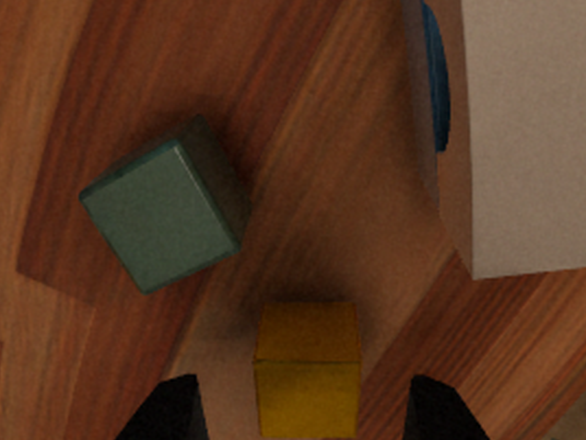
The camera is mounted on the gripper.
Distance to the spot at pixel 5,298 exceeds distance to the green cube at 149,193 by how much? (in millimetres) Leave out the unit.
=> 47
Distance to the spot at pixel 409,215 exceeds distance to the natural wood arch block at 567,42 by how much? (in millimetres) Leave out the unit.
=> 75
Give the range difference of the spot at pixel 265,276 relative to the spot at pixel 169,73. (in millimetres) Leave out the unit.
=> 22
